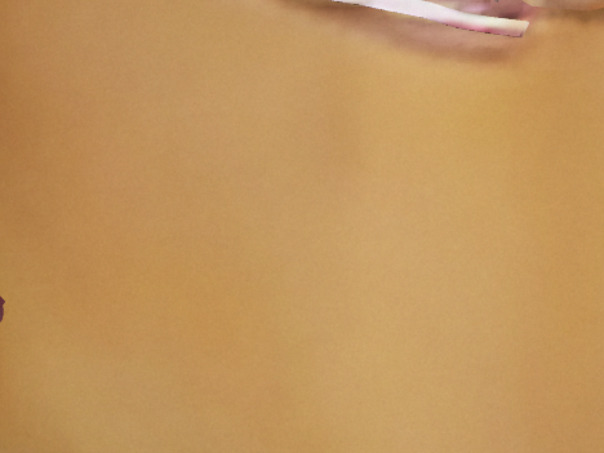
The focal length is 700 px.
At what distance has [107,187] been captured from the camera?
15.5 cm

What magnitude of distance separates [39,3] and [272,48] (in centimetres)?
5.1

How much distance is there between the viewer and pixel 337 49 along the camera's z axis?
16.0cm

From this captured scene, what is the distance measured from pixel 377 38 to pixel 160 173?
58mm

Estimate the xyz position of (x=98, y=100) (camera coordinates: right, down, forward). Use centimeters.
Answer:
(-4.5, -2.8, 15.6)

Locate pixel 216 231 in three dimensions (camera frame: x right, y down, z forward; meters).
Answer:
(-0.019, 0.001, 0.156)

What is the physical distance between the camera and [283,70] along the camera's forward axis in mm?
159

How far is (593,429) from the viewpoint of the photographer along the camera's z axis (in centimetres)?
15.7

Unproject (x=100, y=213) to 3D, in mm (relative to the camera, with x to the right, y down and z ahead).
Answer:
(-44, -3, 155)

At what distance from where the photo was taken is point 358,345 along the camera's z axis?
0.157 m

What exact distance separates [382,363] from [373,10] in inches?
3.17

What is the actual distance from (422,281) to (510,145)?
3.6 centimetres

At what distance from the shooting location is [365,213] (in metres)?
0.156

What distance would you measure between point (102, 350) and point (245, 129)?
58 millimetres

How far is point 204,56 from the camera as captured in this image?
0.158m

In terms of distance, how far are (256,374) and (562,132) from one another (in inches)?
3.44

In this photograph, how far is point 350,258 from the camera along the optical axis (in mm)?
156

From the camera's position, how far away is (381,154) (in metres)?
0.157
